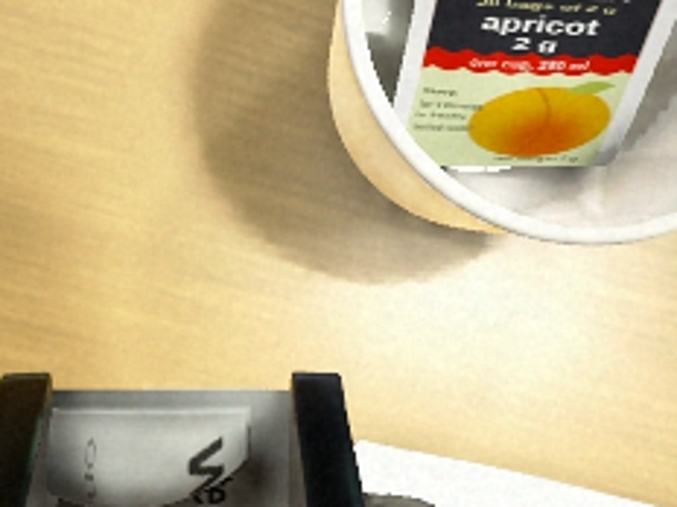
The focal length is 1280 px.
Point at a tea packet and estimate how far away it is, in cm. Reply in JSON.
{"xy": [582, 80], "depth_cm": 28.7}
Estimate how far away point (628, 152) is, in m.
0.30
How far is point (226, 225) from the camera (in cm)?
32.8
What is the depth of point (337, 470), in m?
0.16
